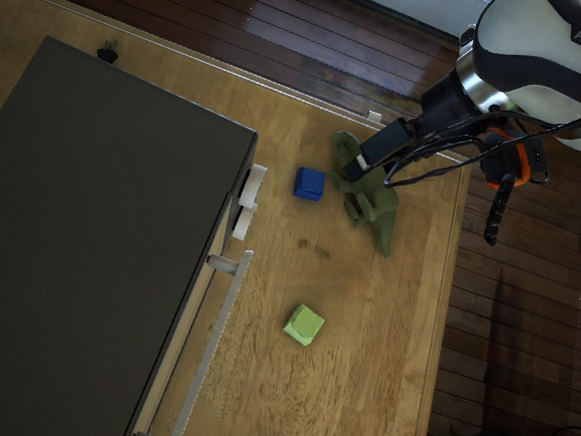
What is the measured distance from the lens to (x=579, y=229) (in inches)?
84.00

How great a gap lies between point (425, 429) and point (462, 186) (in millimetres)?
320

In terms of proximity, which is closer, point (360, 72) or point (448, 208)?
point (448, 208)

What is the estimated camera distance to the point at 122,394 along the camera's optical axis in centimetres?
55.2

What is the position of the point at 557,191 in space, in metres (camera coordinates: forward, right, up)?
(2.159, 0.799, 0.081)

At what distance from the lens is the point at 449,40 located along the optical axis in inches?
87.13

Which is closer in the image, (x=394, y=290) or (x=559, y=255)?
(x=394, y=290)

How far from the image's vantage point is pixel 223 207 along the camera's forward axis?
626 millimetres

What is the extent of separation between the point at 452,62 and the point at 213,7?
0.743m

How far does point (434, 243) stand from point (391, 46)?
136.7 centimetres

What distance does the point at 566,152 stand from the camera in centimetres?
222.0

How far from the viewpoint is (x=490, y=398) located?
6.132 ft

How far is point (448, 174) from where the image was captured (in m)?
0.955

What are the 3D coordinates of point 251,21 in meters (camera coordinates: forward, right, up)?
(2.047, -0.111, 0.555)

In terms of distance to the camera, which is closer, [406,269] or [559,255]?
[406,269]

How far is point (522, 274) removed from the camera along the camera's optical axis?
6.639 ft

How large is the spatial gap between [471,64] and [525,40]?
0.164 m
